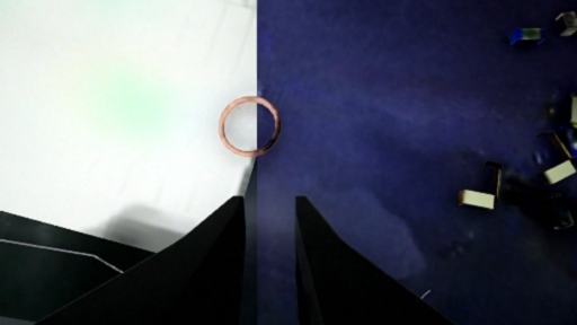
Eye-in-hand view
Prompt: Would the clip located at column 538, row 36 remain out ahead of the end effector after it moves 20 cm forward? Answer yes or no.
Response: No

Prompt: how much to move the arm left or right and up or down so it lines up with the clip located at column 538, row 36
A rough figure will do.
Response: Right by 10 cm and up by 3 cm

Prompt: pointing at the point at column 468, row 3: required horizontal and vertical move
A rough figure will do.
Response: Right by 8 cm and up by 4 cm

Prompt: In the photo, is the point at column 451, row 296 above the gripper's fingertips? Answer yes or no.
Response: No

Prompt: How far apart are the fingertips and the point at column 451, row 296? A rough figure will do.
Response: About 8 cm

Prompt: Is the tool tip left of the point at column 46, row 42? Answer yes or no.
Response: No

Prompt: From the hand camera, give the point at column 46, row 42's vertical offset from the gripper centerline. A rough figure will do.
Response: Up by 3 cm

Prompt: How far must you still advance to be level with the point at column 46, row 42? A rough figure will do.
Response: About 8 cm

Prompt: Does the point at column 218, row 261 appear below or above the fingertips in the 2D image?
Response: Below

